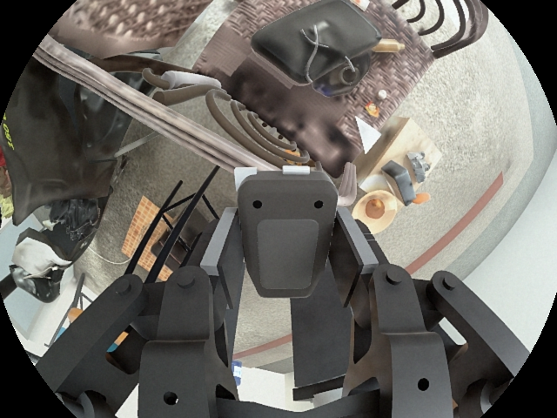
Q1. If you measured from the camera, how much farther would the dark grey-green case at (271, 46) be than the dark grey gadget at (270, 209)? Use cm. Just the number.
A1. 21.9

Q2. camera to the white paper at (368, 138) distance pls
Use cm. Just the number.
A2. 44.9

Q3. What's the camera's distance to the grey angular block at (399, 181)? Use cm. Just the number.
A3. 55.4

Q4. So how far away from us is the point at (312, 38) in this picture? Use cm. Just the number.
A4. 28.0

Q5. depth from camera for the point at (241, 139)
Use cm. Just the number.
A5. 28.2

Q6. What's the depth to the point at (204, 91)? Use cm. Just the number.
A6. 28.8

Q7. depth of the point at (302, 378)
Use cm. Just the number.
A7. 25.4

